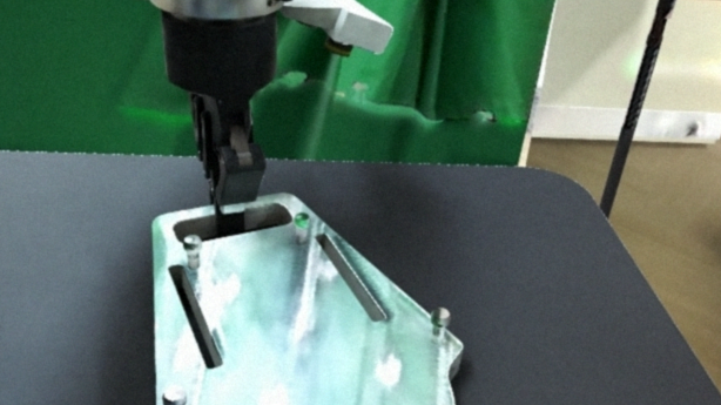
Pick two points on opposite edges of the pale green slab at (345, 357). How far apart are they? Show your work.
True size ≈ 18.3 cm
Opposite edges: (155, 362), (461, 355)
Size in the image = sqrt((461 - 155)^2 + (362 - 355)^2) = 306 px
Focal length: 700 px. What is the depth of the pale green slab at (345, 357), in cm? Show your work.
Distance from the camera = focal length * true size / size in the image = 700 * 18.3 / 306 = 41.9 cm
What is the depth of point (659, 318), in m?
0.512
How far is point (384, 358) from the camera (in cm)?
42.3
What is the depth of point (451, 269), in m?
0.542
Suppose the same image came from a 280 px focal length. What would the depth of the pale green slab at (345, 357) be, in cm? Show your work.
Distance from the camera = focal length * true size / size in the image = 280 * 18.3 / 306 = 16.7 cm
